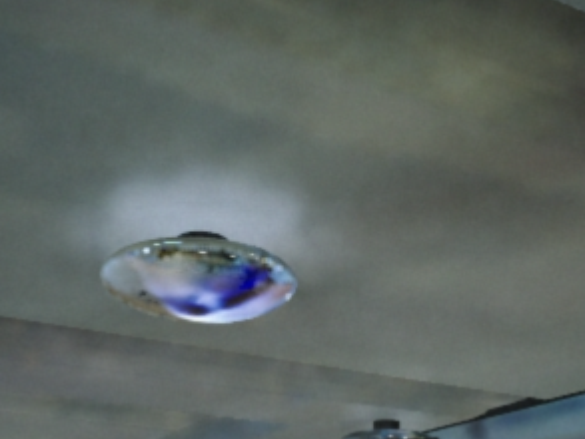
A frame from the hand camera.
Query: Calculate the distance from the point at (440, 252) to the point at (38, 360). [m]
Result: The distance from the point at (440, 252) to the point at (38, 360) is 0.122 metres.
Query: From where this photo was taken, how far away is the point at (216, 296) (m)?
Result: The estimated depth of the point at (216, 296) from the camera is 0.132 metres.
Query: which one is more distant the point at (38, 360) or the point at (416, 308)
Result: Of the two, the point at (38, 360) and the point at (416, 308), the farther is the point at (38, 360).
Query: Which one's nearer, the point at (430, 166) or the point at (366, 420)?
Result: Between the point at (430, 166) and the point at (366, 420), the lens is nearest to the point at (430, 166).
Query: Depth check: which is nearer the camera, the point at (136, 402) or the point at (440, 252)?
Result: In the depth comparison of the point at (136, 402) and the point at (440, 252), the closer one is the point at (440, 252).
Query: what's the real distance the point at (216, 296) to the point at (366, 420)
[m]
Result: A straight line from the point at (216, 296) to the point at (366, 420) would be 0.166 metres long.
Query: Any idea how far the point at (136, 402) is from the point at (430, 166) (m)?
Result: distance from the point at (136, 402) to the point at (430, 166) is roughly 0.176 metres
